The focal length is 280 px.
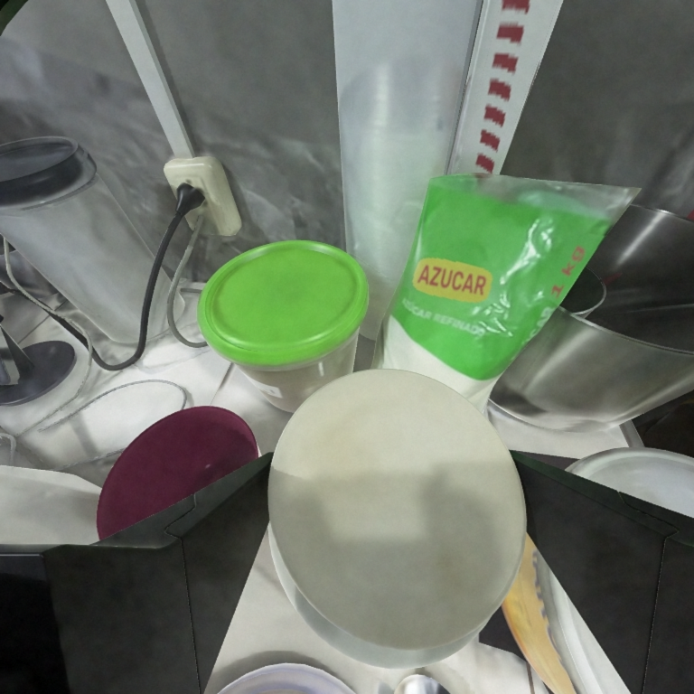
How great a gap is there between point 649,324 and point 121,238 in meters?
0.56

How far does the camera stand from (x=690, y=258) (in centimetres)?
25.4

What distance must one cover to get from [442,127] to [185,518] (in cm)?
24.1

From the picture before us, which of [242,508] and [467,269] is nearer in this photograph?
[242,508]

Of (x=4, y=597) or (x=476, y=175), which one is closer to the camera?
(x=4, y=597)

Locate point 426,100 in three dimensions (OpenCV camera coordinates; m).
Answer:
(0.048, -0.150, 0.171)

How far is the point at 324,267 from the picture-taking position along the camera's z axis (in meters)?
0.26

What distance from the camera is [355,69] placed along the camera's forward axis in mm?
169

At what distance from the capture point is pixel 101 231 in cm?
28.2

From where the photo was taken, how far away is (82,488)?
0.762 ft

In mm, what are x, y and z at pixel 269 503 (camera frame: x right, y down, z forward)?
(-23, 47, 84)

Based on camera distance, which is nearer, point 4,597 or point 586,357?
point 4,597

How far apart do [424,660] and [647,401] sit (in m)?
0.25

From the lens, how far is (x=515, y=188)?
0.570 feet

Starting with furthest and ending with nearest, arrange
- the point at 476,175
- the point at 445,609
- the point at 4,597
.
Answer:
the point at 476,175, the point at 445,609, the point at 4,597

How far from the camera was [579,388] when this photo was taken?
215mm

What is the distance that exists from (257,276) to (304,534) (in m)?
0.22

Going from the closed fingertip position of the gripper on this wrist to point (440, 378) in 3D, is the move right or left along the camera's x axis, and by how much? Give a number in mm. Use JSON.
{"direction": "right", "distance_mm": 59}

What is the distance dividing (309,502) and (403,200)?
21.5 cm

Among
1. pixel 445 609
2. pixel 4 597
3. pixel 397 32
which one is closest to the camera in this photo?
pixel 4 597

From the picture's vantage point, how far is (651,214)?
0.856ft

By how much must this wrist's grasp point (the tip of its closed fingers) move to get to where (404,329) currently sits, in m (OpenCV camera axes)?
(0.031, -0.057, 0.113)

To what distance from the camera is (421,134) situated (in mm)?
184

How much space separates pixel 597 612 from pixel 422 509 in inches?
1.62

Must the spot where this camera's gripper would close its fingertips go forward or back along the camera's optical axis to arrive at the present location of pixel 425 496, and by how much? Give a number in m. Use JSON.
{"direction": "back", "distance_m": 0.022}

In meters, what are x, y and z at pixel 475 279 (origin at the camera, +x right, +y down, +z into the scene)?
(0.086, -0.045, 0.189)

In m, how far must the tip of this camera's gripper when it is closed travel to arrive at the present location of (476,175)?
0.19
